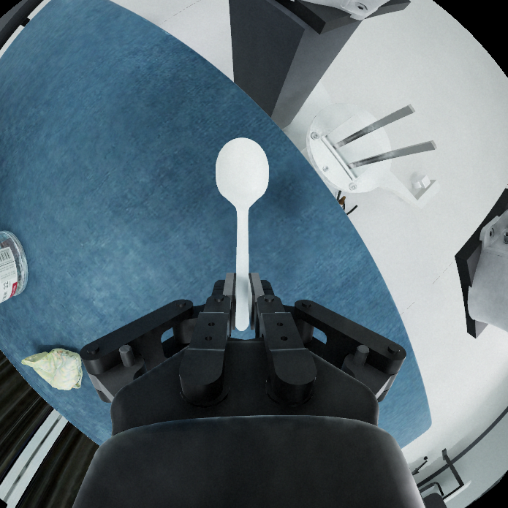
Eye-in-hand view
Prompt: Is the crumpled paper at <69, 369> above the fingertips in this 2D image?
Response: no

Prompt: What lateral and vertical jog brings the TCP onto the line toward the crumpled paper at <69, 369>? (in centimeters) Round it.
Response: left by 24, down by 16

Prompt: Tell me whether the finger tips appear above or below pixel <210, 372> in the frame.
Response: above

